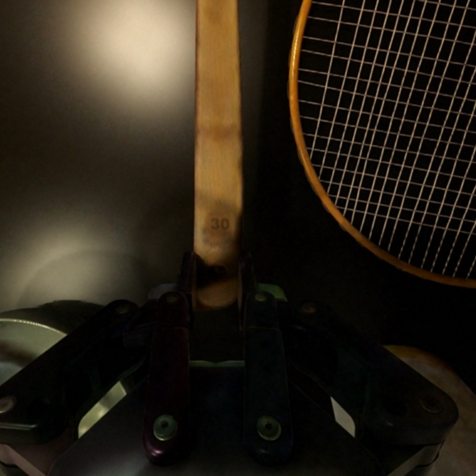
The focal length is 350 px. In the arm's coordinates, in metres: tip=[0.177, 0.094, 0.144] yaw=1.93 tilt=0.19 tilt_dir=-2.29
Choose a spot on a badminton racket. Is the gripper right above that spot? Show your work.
Badminton racket: at (302, 12)
Where the gripper would land: (228, 220)
Gap right in the image ≈ 0.046 m
Gap up in the image ≈ 0.137 m
Image right, in the arm's axes = (cos(yaw), sin(yaw)) = (cos(1.93), sin(1.93)) = (-0.352, 0.936)
Image up, in the arm's axes = (-sin(yaw), cos(yaw)) = (-0.936, -0.352)
Move = gap right × image right + gap up × image up = 0.046 × (-0.352, 0.936) + 0.137 × (-0.936, -0.352) = (-0.144, -0.005) m
Target = tip + move = (0.177, 0.094) + (-0.144, -0.005) = (0.033, 0.089) m
Distance to move = √((-0.144)² + (-0.005)²) = 0.144 m
Lined up (within 0.02 m)? 0.144 ≥ 0.02, so no
